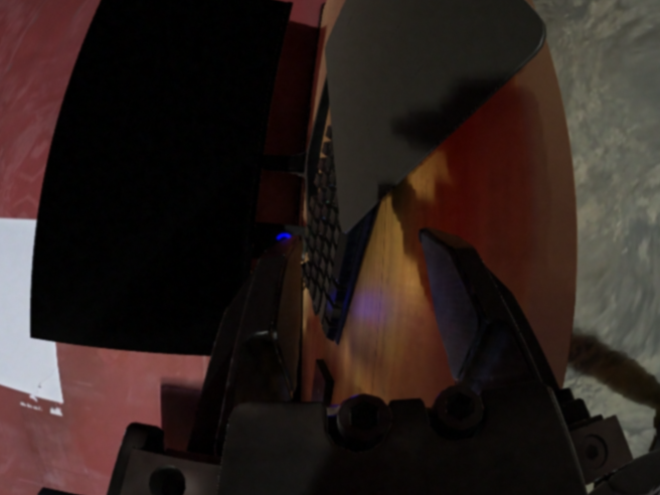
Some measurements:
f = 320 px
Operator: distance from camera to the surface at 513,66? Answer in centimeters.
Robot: roughly 9.7 centimeters
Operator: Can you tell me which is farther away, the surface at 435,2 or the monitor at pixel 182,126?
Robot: the monitor at pixel 182,126
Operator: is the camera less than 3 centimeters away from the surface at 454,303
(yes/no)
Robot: no
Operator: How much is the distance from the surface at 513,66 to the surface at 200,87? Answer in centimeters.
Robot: roughly 46.9 centimeters
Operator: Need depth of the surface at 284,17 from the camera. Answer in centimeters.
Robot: roughly 45.5 centimeters
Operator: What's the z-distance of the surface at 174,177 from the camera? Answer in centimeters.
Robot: roughly 42.1 centimeters
